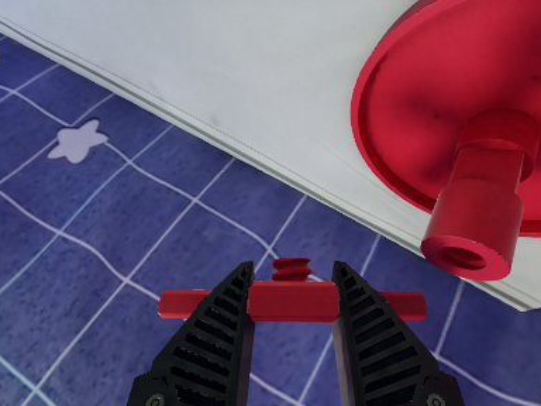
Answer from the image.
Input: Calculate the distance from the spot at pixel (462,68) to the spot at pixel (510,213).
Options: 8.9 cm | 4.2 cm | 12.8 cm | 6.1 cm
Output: 8.9 cm
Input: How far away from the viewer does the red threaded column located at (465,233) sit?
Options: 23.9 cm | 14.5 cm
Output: 14.5 cm
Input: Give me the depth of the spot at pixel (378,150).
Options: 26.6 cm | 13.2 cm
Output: 26.6 cm
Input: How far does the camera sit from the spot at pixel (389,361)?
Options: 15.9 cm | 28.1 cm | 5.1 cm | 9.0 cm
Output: 9.0 cm
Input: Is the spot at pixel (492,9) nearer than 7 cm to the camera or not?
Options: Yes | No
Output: No
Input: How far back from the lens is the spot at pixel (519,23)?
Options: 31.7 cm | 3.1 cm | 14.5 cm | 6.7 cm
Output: 14.5 cm
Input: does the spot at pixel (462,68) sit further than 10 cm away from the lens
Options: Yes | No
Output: Yes
